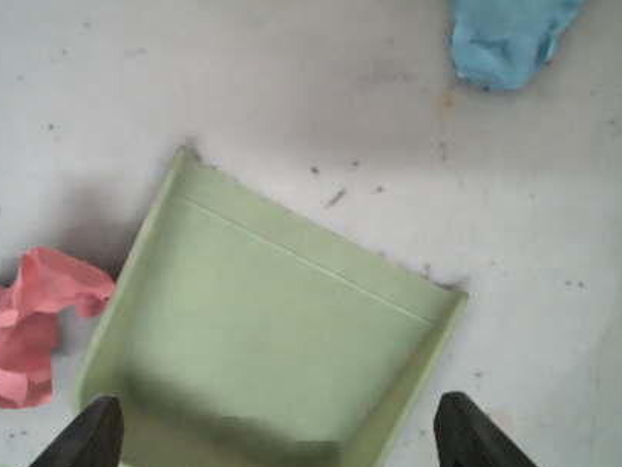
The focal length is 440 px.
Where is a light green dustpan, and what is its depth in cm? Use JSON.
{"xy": [310, 348], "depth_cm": 18.5}
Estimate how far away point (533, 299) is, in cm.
19.1
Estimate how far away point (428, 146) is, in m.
0.179
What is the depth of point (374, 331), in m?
0.185
